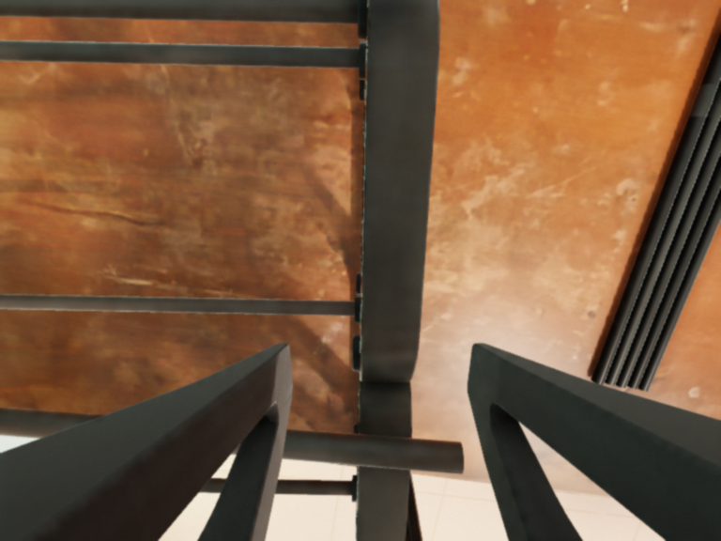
<question>is the black rod at pixel 656,294 further away than 150 millimeters from cam</question>
<answer>Yes.</answer>
<question>Checking: how far is the point at 384,23 from my camera right now?</question>
<answer>105 millimeters.</answer>
<question>Which of the point at 389,243 and the point at 687,150 is the camera farther from?</question>
<answer>The point at 687,150.</answer>
<question>Say the depth of the point at 687,239.</question>
<answer>310 millimeters.</answer>
<question>does the camera sit more than 240 millimeters from the point at 387,328</question>
<answer>No.</answer>
